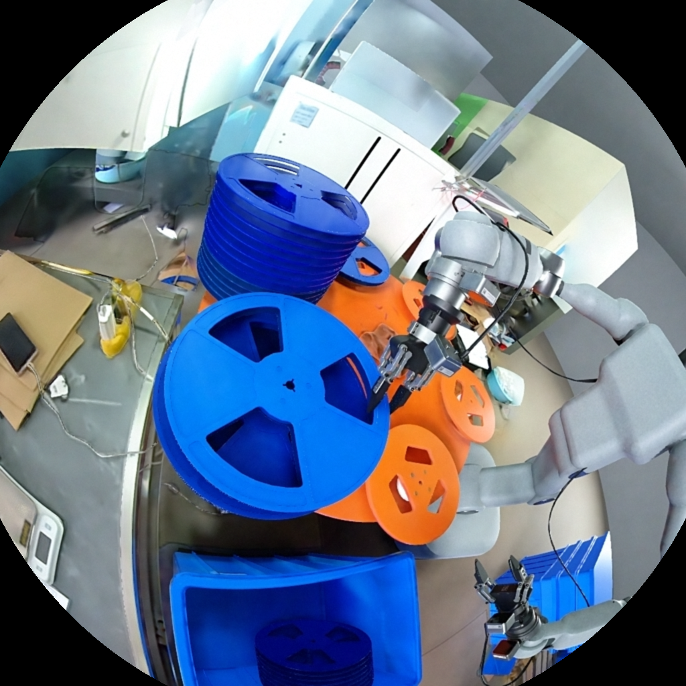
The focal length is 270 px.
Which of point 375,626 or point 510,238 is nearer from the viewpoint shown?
point 510,238

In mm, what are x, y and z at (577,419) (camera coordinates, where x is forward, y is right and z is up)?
(477, 605, -198)

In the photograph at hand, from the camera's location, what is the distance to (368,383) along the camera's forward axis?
440 millimetres

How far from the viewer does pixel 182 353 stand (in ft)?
0.96

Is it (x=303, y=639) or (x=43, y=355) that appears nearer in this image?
(x=43, y=355)

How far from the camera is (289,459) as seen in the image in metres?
0.32

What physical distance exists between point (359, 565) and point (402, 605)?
0.25 meters

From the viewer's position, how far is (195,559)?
44.2cm

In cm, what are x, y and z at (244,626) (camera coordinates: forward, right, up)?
(43.4, -30.0, -86.6)

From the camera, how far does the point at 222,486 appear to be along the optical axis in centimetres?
23.5

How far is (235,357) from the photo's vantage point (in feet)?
1.08

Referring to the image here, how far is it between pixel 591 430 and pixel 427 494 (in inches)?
17.60

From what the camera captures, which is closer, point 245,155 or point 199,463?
point 199,463

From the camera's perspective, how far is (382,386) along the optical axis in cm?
37.9

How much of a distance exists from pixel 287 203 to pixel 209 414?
0.39m

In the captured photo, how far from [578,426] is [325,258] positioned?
2.388 ft

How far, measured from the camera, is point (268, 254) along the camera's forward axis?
407 millimetres
